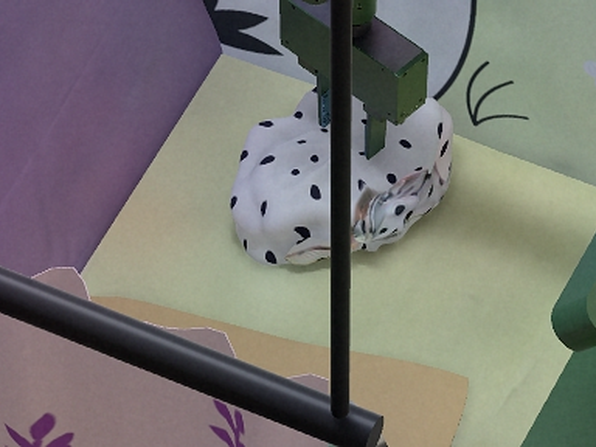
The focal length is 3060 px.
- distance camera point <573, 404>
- 8 feet
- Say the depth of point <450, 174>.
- 10 feet
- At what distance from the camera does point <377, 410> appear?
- 10 feet
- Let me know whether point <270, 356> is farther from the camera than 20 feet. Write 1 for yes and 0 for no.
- 0
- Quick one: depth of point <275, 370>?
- 10 feet
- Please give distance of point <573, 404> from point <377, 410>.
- 2 feet
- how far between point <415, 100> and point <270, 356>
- 1 foot
